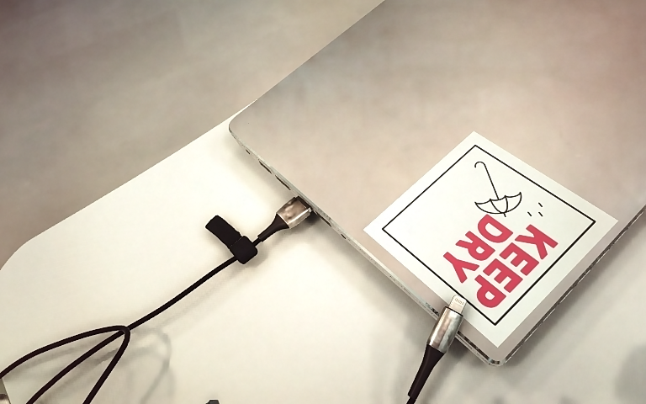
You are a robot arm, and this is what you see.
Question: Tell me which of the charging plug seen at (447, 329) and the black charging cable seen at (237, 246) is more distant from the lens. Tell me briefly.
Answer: The black charging cable is further away.

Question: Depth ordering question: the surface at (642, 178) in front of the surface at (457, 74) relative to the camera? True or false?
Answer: true

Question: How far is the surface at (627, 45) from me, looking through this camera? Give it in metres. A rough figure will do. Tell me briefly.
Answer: That's 0.30 meters.

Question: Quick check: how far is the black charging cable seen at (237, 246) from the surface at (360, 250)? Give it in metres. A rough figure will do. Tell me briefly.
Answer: About 0.07 meters, straight-line.

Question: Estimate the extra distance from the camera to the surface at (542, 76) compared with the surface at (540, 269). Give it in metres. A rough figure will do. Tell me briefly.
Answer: The gap is 0.06 meters.

